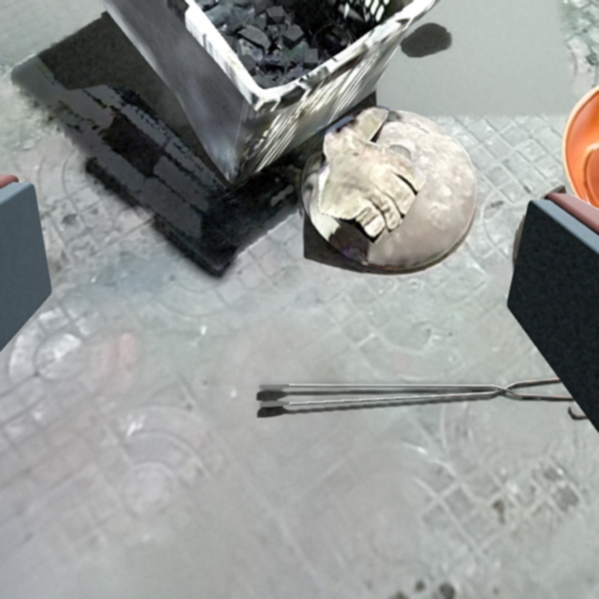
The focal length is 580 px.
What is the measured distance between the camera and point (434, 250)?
929 millimetres

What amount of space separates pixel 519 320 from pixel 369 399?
2.567 ft

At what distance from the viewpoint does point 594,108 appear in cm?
86.9

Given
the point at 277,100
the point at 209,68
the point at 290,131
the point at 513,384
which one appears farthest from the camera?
the point at 290,131

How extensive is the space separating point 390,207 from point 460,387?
292mm

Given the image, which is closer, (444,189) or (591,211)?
(591,211)

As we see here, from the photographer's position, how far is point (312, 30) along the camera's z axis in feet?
3.441

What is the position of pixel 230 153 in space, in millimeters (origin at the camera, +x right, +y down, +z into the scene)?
(-109, -232, 920)

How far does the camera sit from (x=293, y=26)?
101.5 cm

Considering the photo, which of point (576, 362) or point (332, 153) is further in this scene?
point (332, 153)

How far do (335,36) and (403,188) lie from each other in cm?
34.4

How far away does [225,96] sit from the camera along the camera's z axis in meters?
0.817

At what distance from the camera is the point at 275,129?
34.72 inches

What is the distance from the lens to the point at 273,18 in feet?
3.337

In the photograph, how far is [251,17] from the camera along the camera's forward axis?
3.382ft

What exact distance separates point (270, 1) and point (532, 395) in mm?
806

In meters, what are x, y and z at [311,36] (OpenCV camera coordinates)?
(0.021, -0.468, 1.036)
